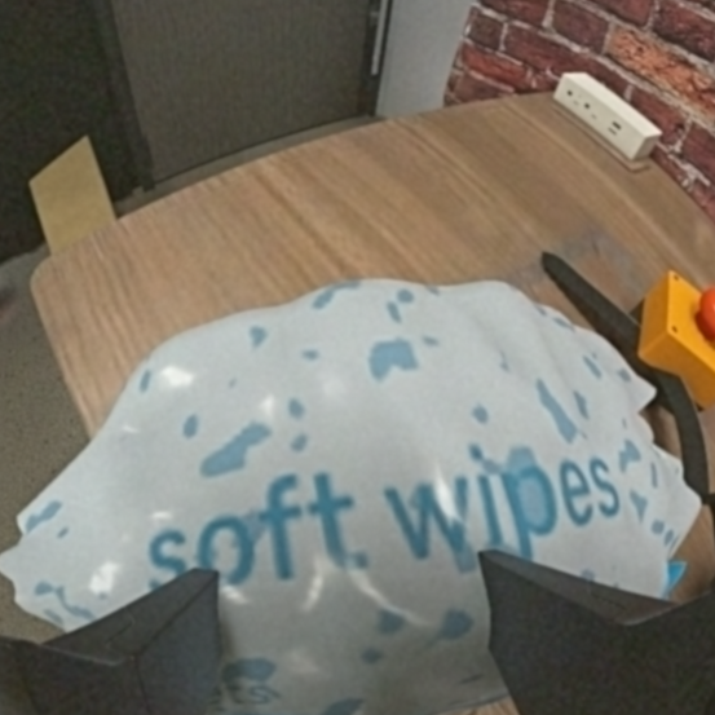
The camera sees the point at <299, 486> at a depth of 4.0 inches.
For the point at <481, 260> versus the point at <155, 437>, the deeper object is the point at <481, 260>.
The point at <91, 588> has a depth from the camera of 3.3 inches.
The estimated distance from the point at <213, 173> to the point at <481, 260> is 60.6 inches.
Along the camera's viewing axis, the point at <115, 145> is 51.0 inches out.
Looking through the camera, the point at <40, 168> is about 45.4 inches away.
